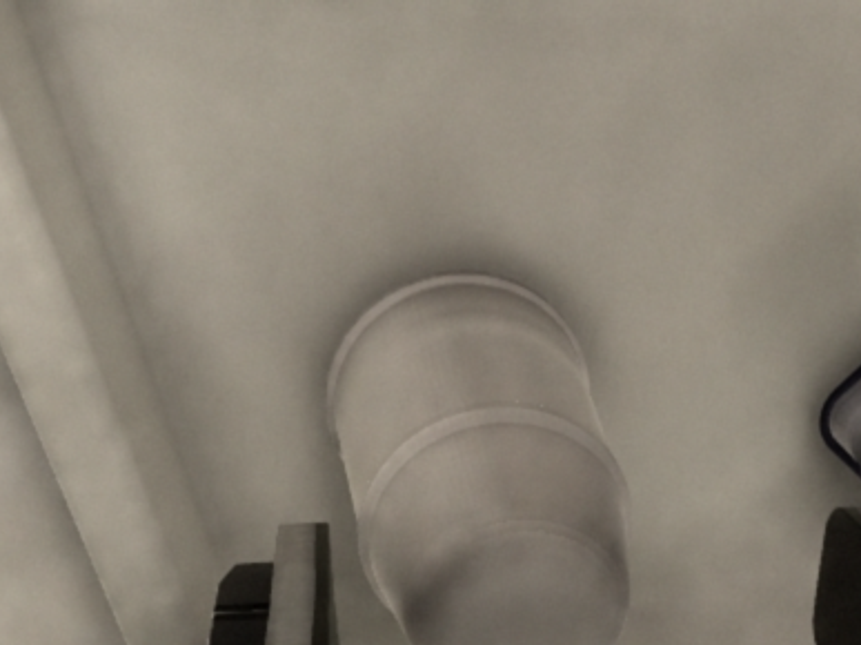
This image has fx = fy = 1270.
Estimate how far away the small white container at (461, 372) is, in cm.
17.4
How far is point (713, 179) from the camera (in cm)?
20.6
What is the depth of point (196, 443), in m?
0.224
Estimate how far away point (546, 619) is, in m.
0.156
